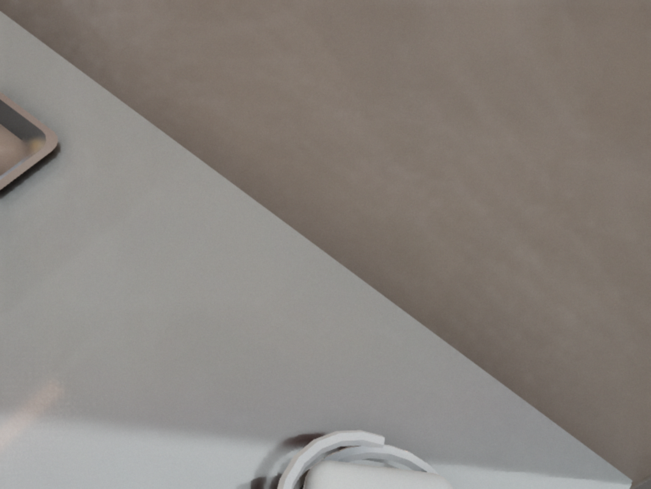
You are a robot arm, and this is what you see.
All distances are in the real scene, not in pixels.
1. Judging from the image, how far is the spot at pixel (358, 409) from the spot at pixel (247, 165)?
Roughly 9.7 centimetres
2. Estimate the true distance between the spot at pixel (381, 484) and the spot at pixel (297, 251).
Roughly 11.5 centimetres
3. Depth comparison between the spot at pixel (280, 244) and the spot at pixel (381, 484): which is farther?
The spot at pixel (280, 244)
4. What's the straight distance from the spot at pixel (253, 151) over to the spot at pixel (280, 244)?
Roughly 3.7 centimetres
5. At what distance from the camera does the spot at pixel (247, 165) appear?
Roughly 27.5 centimetres
